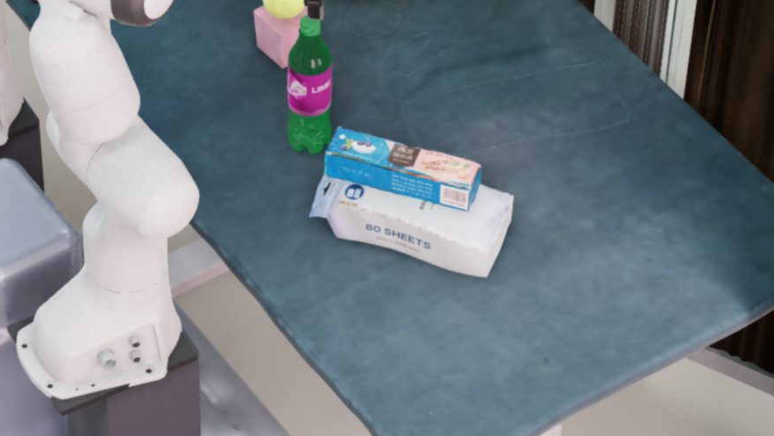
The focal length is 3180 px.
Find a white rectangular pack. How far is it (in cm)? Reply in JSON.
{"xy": [436, 233], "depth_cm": 437.6}
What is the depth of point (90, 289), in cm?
421.7
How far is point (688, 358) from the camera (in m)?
5.153
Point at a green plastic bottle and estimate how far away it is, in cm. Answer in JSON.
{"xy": [310, 82], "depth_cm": 446.9}
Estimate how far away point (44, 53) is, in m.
3.860
